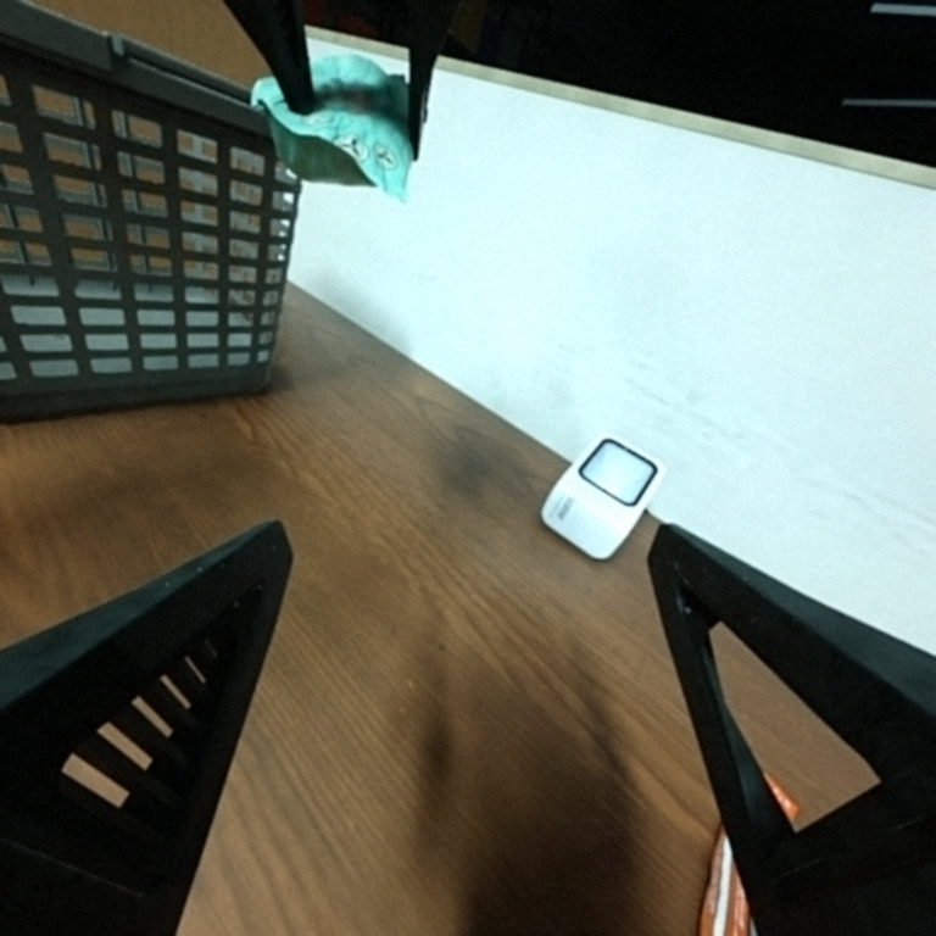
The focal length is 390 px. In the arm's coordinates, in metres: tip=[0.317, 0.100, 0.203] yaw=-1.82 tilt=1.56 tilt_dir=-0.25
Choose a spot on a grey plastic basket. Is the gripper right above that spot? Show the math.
Grey plastic basket: at (131, 334)
Going straight down, the gripper lands at: (350, 798)
Gap right in the image ~ -0.279 m
Gap up in the image ~ 0.279 m
Image right, in the arm's axes = (cos(yaw), sin(yaw)) = (cos(-1.82), sin(-1.82)) = (-0.247, -0.969)
Image up, in the arm's axes = (-sin(yaw), cos(yaw)) = (0.969, -0.247)
Move = gap right * image right + gap up * image up = -0.279 * (-0.247, -0.969) + 0.279 * (0.969, -0.247) = (0.339, 0.201) m
Goal = tip + move = (0.317, 0.100) + (0.339, 0.201) = (0.656, 0.301) m
Distance to move = sqrt(0.339**2 + 0.201**2) = 0.394 m
Lined up (within 0.02 m)? 0.394 >= 0.02, so no
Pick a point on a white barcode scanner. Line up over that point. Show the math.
White barcode scanner: at (618, 482)
Going straight down, the gripper lands at: (350, 798)
Gap right in the image ~ 0.218 m
Gap up in the image ~ 0.284 m
Image right, in the arm's axes = (cos(yaw), sin(yaw)) = (cos(-1.82), sin(-1.82)) = (-0.247, -0.969)
Image up, in the arm's axes = (-sin(yaw), cos(yaw)) = (0.969, -0.247)
Move = gap right * image right + gap up * image up = 0.218 * (-0.247, -0.969) + 0.284 * (0.969, -0.247) = (0.221, -0.281) m
Goal = tip + move = (0.317, 0.100) + (0.221, -0.281) = (0.538, -0.181) m
Distance to move = sqrt(0.221**2 + (-0.281)**2) = 0.357 m
Lined up before moving (within 0.02 m)? 0.357 >= 0.02, so no
